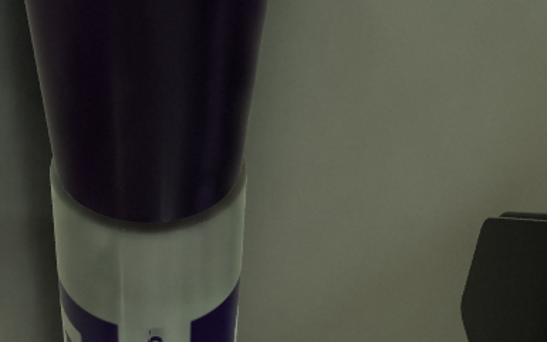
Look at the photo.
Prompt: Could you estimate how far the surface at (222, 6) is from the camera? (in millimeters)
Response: 65 millimeters.

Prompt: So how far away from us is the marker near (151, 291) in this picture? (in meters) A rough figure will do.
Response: 0.08 meters.

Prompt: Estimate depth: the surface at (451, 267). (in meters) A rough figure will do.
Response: 0.14 meters.

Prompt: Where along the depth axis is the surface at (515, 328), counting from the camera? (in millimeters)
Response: 79 millimeters.

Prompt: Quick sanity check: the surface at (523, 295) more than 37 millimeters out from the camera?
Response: Yep.

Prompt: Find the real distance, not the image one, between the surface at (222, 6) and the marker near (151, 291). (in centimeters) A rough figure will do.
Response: 3 centimeters.

